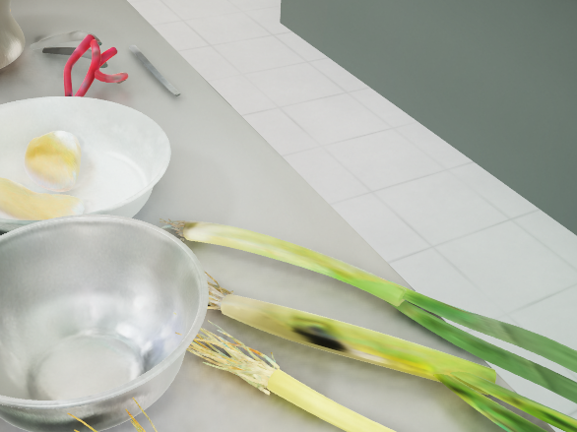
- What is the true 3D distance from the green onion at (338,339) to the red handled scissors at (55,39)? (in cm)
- 60 centimeters
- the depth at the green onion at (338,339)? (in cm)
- 52 centimeters
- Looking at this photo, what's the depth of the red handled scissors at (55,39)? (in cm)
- 91 centimeters
